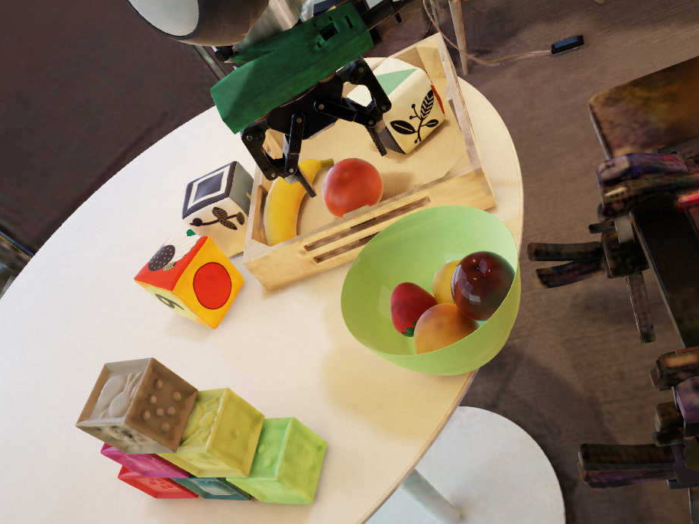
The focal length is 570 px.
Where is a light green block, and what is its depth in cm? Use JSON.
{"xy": [276, 472], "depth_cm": 44.7}
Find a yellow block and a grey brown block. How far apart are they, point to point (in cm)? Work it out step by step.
Yellow block: at (213, 416), depth ~ 44.3 cm
Grey brown block: at (115, 417), depth ~ 41.0 cm
Difference across the image ~ 6.2 cm
Depth difference = 44.3 - 41.0 = 3.3 cm
Distance = sqrt(difference across the image**2 + depth difference**2) = sqrt(6.2**2 + 3.3**2) = 7.0 cm
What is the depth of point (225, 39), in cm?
36.2
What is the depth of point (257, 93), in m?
0.443
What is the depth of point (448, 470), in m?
1.561
